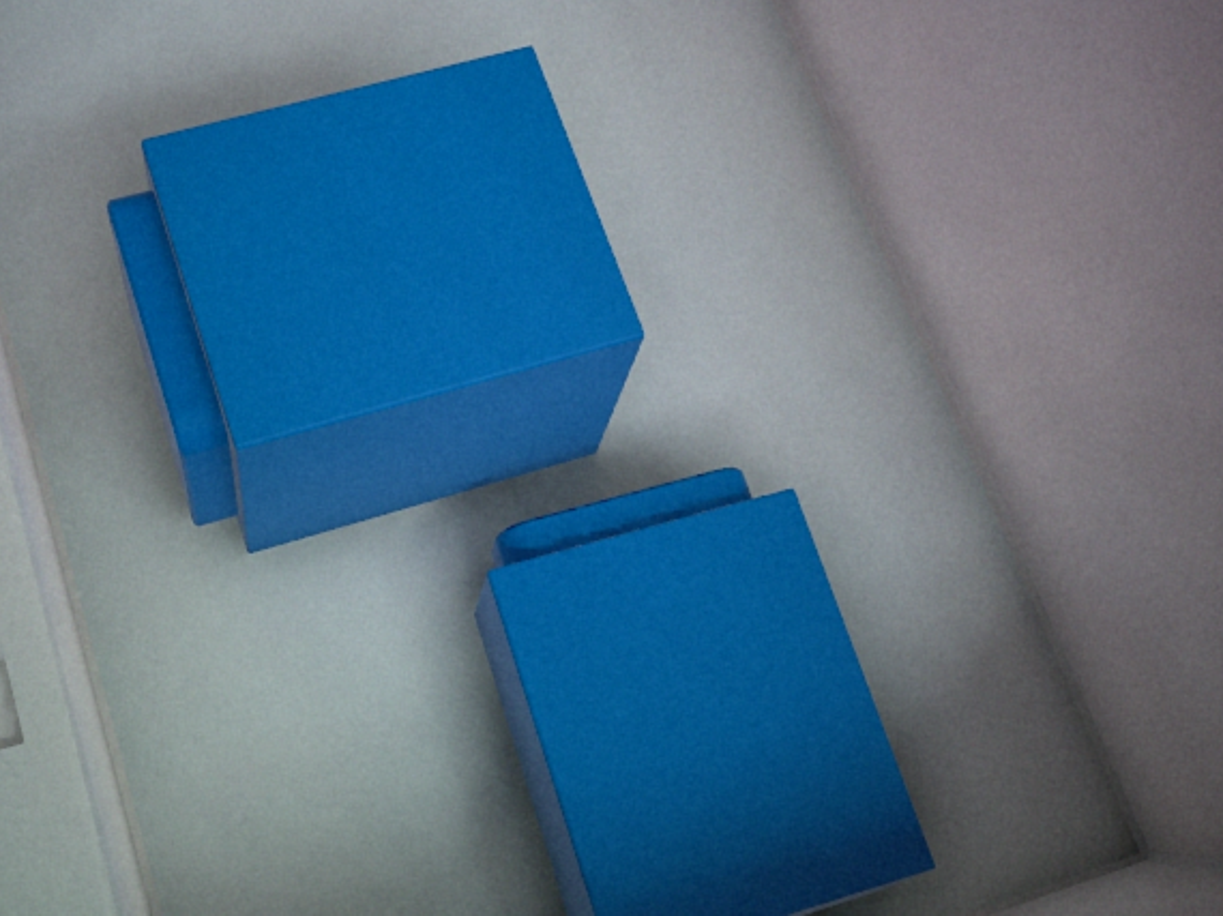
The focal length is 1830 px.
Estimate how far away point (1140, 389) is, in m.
0.17
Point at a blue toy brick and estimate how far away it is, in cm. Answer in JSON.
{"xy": [413, 226], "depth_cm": 16.9}
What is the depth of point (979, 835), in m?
0.19
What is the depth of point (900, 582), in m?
0.20
